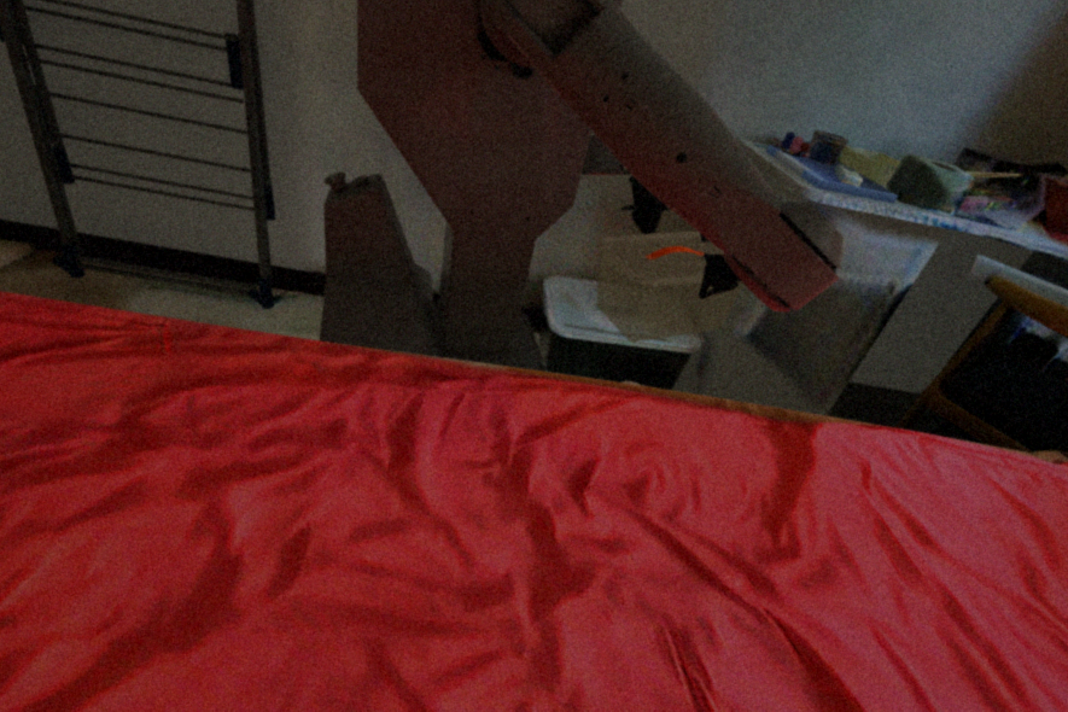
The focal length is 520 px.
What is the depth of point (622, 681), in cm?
47.6
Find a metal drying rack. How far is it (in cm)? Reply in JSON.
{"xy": [247, 77], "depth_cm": 132.4}
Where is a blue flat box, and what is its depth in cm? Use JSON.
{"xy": [821, 179], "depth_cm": 113.6}
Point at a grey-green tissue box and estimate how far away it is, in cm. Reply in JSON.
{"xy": [944, 190], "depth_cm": 114.1}
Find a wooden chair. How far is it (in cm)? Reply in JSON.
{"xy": [1025, 416], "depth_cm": 114.4}
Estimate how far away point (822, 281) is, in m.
0.547
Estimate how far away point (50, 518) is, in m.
0.491
